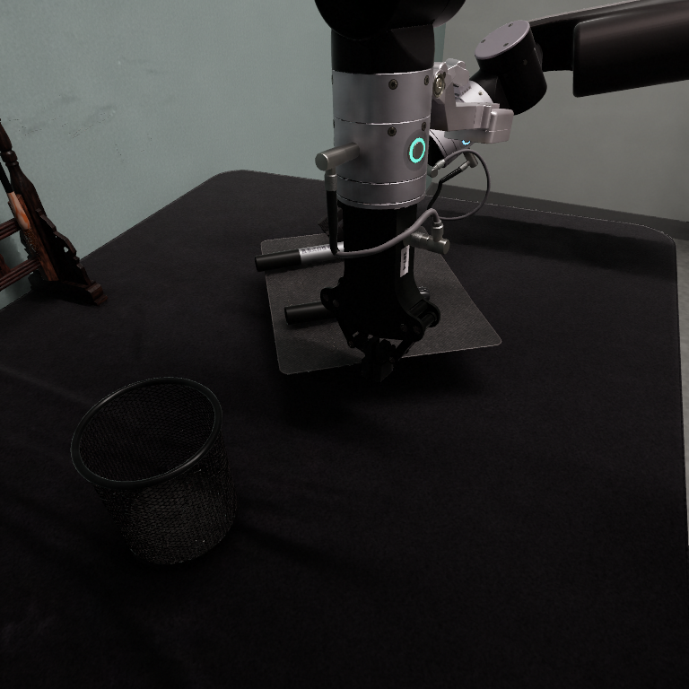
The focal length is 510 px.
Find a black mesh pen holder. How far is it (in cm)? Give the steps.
Position in the image: (161, 516)
Edges: (117, 389), (219, 545)
Size in pixels = √((219 - 117)² + (545 - 389)²) = 186 px
Actual size ≈ 12.8 cm
Distance from the camera = focal length × actual size / size in pixels = 510 × 12.8 / 186 = 35.1 cm
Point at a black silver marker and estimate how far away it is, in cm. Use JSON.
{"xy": [297, 312], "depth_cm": 45.1}
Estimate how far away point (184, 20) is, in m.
0.76
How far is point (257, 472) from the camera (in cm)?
40.2
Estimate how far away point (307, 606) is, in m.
0.32
